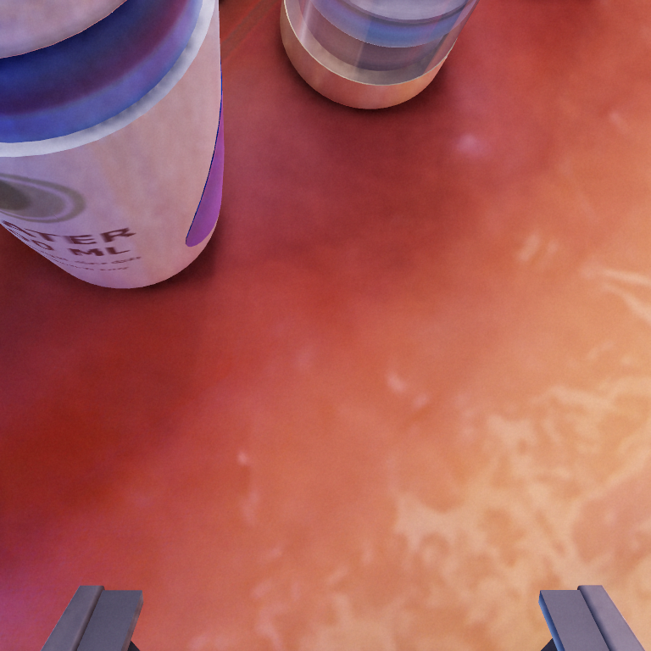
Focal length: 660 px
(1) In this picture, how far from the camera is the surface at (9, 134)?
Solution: 106 millimetres
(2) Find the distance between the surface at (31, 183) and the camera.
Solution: 122 millimetres
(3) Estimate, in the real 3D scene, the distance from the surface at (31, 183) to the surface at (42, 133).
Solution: 18 millimetres
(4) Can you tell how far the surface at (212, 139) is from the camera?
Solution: 161 millimetres
